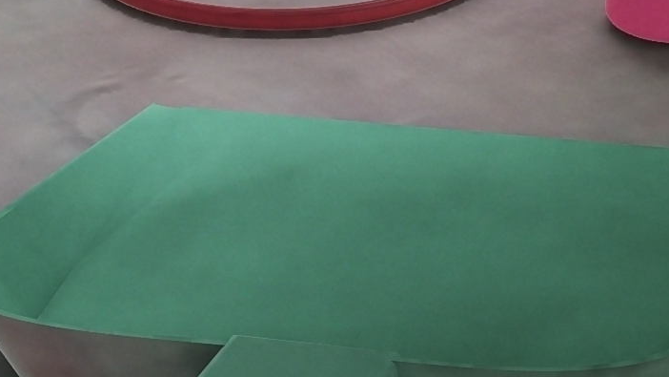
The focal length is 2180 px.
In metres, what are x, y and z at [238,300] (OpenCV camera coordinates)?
(-0.018, 0.021, 0.410)

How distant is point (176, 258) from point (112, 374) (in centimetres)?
6.5

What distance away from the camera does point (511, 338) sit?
0.40 m

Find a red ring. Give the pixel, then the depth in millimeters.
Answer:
[254, 16], 520 millimeters

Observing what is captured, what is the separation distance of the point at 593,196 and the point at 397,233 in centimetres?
4.2

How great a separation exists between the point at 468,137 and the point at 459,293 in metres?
0.06

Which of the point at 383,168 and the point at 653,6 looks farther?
the point at 653,6

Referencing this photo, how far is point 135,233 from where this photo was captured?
17.02 inches

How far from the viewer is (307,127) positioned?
473mm

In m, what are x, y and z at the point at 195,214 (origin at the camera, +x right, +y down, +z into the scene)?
(-0.028, 0.005, 0.439)

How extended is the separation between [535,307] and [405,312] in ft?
0.08

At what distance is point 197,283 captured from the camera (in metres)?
0.41

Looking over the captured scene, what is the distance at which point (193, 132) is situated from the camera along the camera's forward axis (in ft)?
1.55

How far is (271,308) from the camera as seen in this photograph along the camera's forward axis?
40.7 centimetres

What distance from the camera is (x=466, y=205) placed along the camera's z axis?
0.44 metres

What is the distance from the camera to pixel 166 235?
0.43m

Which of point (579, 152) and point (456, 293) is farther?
point (579, 152)
